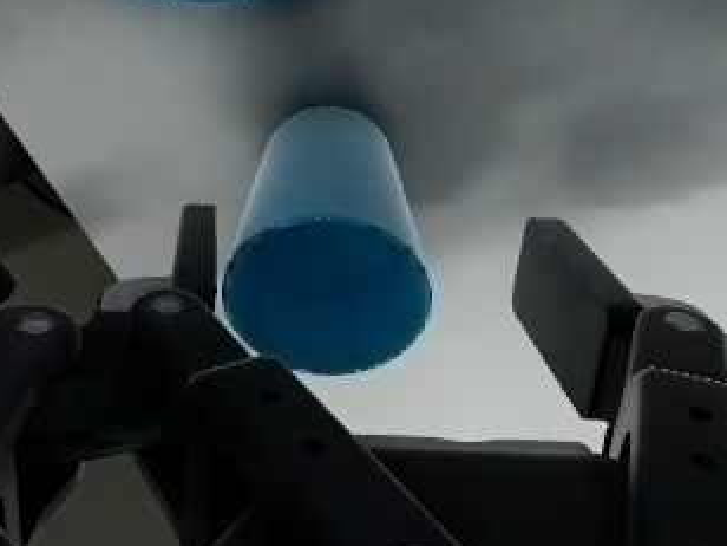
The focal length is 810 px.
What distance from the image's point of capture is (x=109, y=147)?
0.652ft

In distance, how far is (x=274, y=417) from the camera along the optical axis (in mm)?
92

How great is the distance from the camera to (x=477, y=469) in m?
0.100

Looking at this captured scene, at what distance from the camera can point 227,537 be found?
8.6 cm

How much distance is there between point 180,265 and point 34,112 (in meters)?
0.087

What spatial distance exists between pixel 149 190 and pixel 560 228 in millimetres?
103

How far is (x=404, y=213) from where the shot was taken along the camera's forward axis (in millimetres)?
167

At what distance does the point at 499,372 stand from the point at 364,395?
40 millimetres

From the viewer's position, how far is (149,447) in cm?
12.2

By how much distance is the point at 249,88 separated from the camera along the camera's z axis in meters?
0.190

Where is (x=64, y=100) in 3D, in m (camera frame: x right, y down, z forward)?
(-0.074, -0.043, 0.190)

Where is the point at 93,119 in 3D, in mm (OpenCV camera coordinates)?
(-68, -38, 193)

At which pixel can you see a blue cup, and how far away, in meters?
(289, 301), 0.185 meters

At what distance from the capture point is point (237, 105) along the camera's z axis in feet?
0.632
